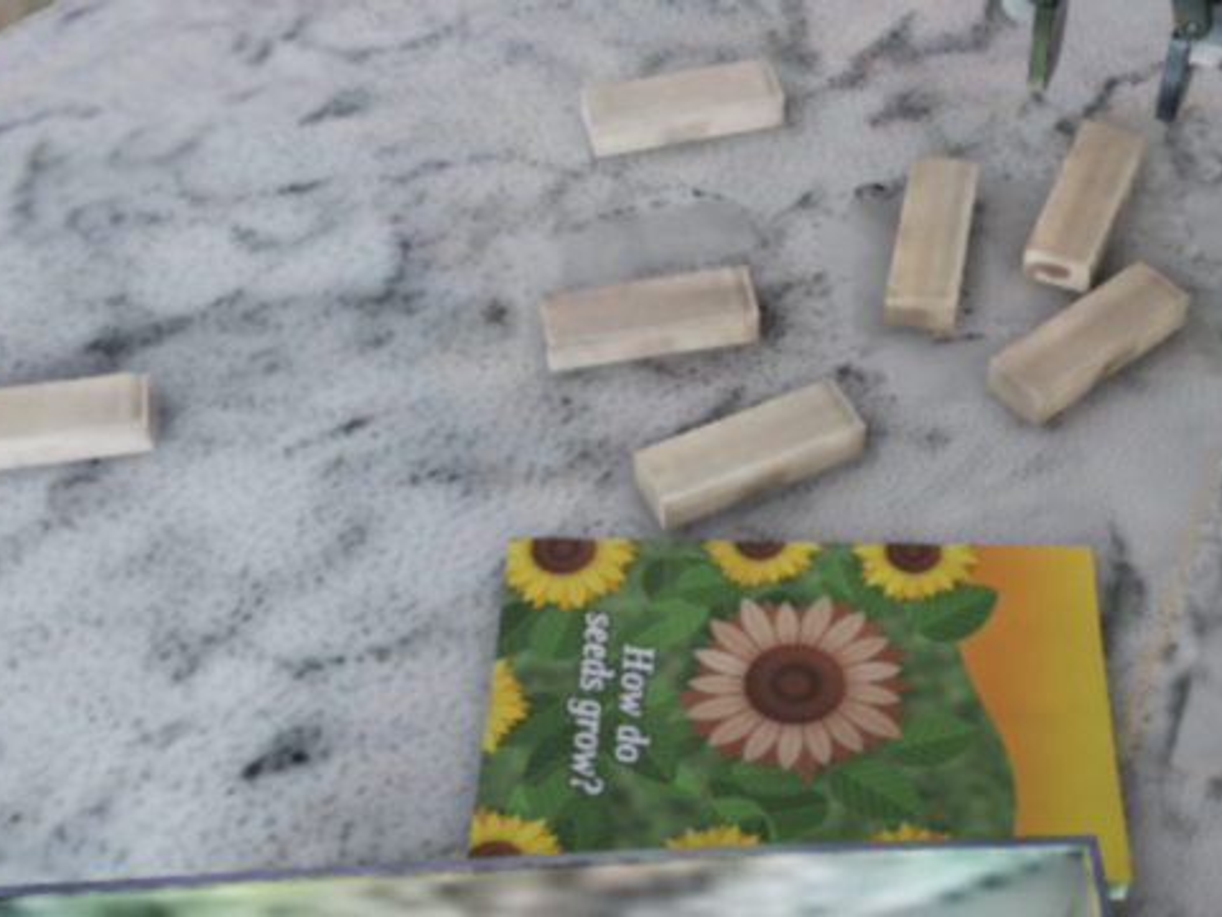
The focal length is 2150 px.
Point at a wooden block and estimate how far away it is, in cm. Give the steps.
Location: (1101, 192)
Endpoints: (1051, 191), (1117, 219)
Size in pixels = √((1117 - 1051)² + (219 - 191)²) = 72 px
Physical size ≈ 2.6 cm
Depth = focal length · physical size / size in pixels = 2150 · 2.6 / 72 = 77.6 cm
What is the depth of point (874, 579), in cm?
69.0
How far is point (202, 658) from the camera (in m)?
0.682
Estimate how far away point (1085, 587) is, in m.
0.688
